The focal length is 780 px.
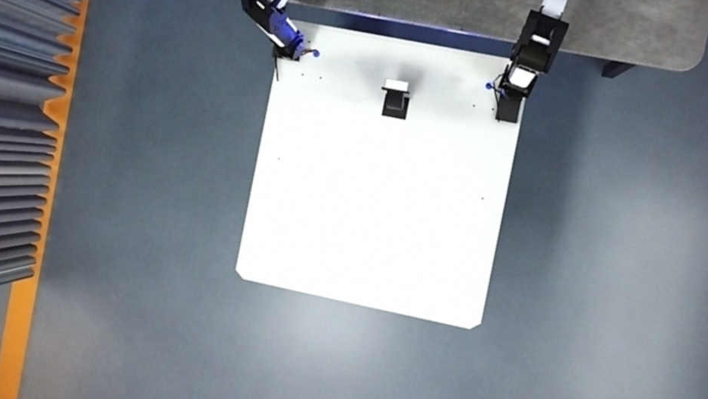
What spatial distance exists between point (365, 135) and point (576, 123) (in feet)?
3.370

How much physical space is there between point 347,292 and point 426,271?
21.8 cm

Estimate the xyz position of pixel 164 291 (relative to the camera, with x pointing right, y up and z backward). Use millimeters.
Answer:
(-718, -348, -2956)

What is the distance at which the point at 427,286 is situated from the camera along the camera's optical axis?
206.5cm

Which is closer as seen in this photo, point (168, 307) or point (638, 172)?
point (638, 172)

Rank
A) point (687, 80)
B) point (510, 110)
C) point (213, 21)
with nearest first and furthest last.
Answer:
point (510, 110) < point (687, 80) < point (213, 21)

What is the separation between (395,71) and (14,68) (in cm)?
143.6

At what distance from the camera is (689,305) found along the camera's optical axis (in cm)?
274.4

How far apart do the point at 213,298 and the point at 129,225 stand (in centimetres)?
42.5

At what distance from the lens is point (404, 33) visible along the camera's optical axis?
2.823 metres

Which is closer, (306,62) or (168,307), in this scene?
(306,62)

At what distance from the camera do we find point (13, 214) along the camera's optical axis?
2.751 meters

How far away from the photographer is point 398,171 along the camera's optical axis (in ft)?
6.803

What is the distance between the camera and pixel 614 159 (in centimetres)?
275.5

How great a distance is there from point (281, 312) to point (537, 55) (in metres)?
1.606

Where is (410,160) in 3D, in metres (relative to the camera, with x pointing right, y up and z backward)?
(0.150, 0.103, -2.070)

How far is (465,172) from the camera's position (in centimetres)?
205.4

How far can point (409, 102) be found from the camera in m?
2.070

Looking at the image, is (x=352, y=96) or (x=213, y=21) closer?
(x=352, y=96)

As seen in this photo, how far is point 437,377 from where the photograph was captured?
2.851 meters

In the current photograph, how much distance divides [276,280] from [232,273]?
33.55 inches

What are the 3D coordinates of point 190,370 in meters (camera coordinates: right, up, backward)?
(-0.619, -0.646, -2.955)

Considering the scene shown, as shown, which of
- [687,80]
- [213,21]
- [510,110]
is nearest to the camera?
[510,110]
